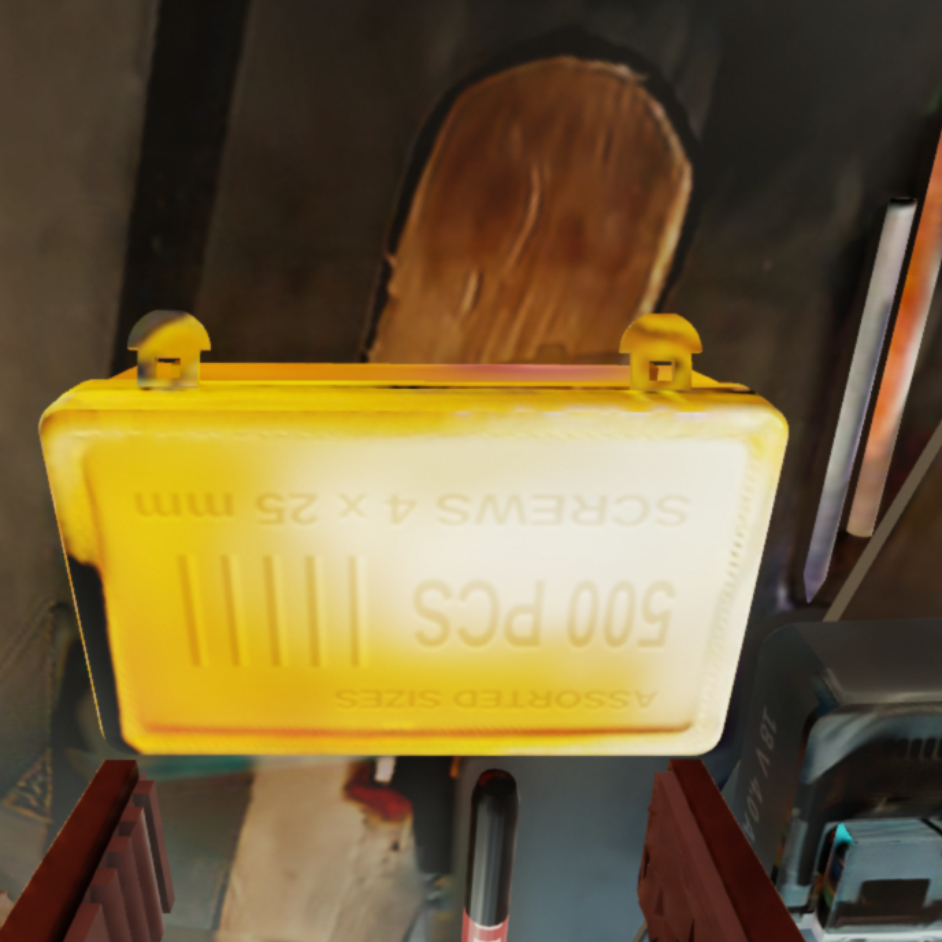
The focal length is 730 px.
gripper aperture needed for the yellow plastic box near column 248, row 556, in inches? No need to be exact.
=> 4 inches.
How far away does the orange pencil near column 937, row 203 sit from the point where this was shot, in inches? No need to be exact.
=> 8 inches.
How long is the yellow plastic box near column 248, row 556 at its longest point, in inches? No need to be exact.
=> 7 inches.
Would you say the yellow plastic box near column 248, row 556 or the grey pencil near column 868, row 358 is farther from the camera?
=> The grey pencil.
